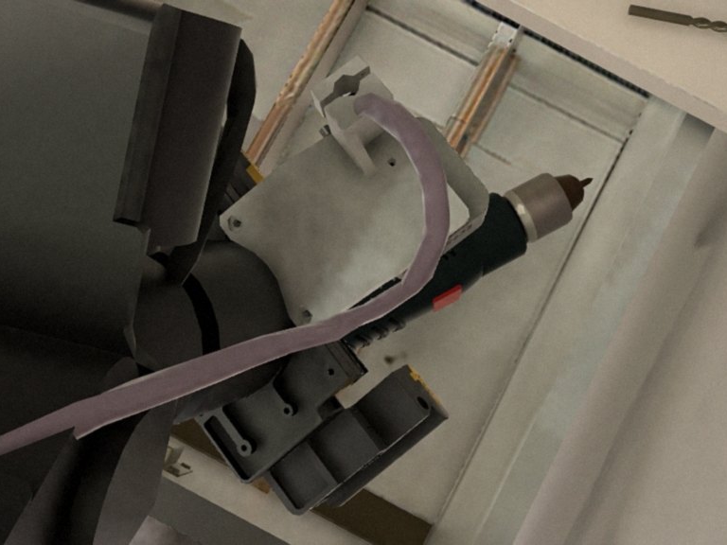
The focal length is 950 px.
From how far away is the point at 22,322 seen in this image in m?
0.218

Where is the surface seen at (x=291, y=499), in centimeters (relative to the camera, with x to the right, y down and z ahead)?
(-2.7, 8.4, 35.3)

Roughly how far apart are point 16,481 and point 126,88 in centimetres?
9.0

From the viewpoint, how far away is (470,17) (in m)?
0.678

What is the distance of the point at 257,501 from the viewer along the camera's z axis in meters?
0.520

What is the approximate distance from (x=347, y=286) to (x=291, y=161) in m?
0.046

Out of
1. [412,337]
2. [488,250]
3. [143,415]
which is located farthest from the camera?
[412,337]

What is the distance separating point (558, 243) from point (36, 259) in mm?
486

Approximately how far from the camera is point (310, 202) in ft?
1.035

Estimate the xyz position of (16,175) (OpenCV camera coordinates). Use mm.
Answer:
(-76, -21, 212)

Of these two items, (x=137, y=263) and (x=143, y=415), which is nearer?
(x=143, y=415)

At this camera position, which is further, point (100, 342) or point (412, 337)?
point (412, 337)

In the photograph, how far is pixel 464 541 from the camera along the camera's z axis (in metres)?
0.494

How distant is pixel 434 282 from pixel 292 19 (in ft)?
0.797

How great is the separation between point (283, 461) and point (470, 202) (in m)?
0.120

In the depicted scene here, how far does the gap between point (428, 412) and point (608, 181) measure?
1.204ft

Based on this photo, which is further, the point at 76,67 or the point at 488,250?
the point at 488,250

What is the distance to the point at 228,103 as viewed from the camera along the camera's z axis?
273 millimetres

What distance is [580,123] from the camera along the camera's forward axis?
0.668 meters

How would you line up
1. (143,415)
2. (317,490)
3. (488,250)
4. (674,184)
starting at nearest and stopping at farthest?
(143,415) < (317,490) < (674,184) < (488,250)

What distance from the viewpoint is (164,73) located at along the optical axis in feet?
0.735

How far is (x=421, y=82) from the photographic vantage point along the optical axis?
66.9 centimetres

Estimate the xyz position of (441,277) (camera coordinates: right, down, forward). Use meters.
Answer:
(0.045, 0.003, 0.546)
